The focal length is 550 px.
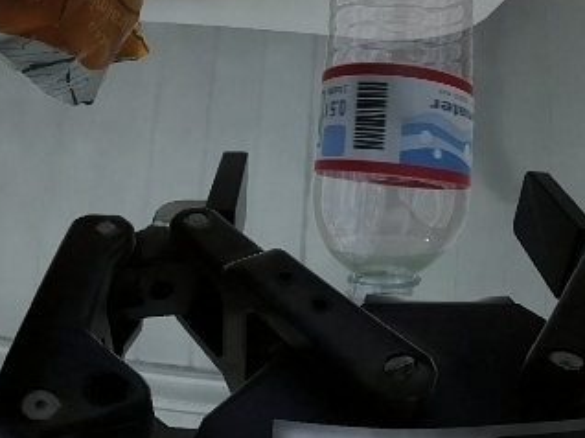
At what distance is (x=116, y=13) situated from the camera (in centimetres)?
29.7

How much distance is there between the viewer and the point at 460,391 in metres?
0.079

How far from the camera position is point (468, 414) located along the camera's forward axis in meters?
0.075

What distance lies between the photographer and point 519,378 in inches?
3.11

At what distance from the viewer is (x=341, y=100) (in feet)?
0.652

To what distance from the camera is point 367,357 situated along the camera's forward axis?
7.5cm

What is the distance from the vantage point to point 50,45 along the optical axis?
25.9 cm

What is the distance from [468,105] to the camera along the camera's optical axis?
0.200m

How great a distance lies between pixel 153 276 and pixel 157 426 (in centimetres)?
3.9

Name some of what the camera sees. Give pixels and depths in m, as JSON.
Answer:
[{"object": "water bottle", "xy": [378, 85], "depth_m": 0.190}]

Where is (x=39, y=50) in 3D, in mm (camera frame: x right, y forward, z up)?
(-134, 257, 85)

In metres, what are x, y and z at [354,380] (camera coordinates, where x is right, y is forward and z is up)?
(0.008, 0.074, -0.023)
